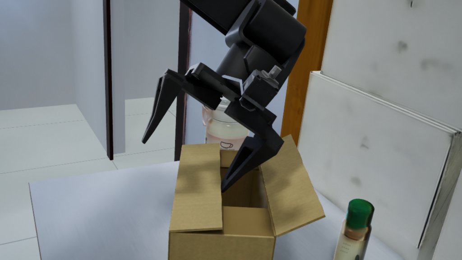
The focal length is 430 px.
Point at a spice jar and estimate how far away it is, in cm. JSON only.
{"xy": [356, 245], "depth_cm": 53.3}
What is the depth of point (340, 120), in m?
0.692
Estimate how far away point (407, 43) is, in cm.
57.3
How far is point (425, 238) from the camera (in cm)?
57.6
